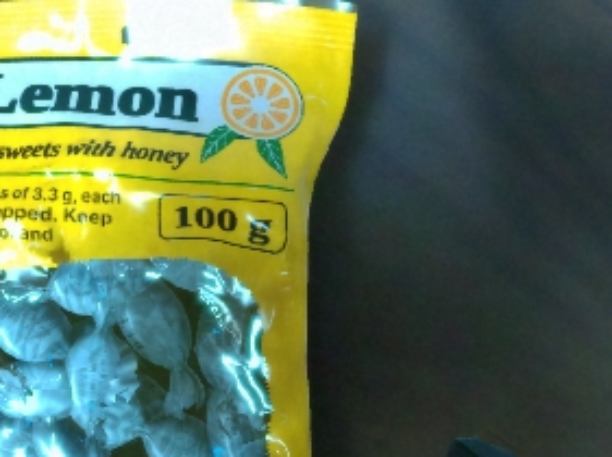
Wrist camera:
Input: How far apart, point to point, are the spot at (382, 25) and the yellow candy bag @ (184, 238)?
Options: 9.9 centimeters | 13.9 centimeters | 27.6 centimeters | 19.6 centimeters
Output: 9.9 centimeters
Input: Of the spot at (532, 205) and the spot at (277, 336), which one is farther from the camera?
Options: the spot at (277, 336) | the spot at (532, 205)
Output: the spot at (532, 205)
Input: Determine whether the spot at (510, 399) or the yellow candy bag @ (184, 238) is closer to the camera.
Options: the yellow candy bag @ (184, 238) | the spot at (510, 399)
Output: the yellow candy bag @ (184, 238)
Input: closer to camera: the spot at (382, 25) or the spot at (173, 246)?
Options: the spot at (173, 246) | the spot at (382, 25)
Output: the spot at (173, 246)
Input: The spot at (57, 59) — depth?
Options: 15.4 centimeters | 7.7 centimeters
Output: 15.4 centimeters
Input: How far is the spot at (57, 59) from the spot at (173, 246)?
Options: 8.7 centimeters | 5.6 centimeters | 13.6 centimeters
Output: 5.6 centimeters
